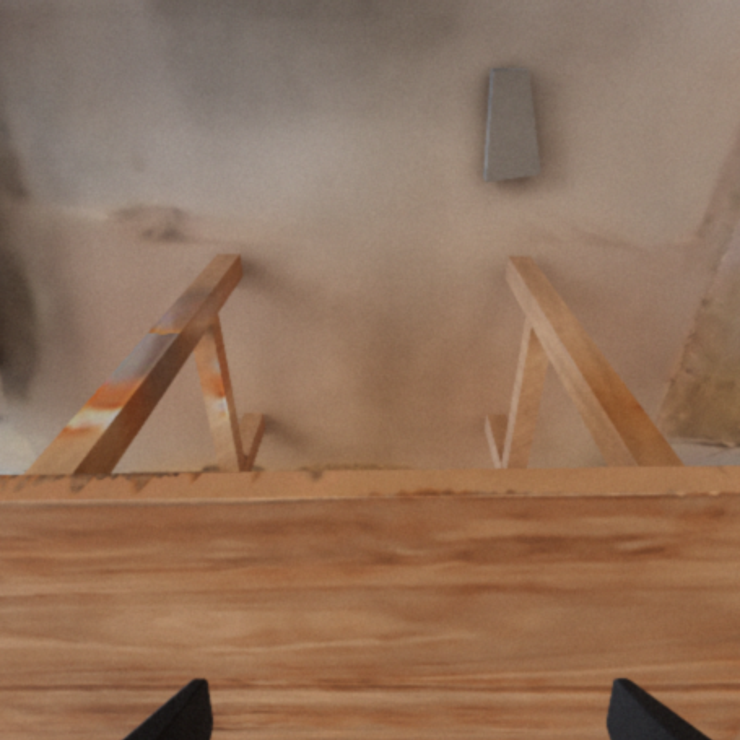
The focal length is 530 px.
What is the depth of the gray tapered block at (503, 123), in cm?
80.6
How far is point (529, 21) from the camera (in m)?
0.760
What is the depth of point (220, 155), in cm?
85.7
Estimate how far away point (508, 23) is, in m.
0.761
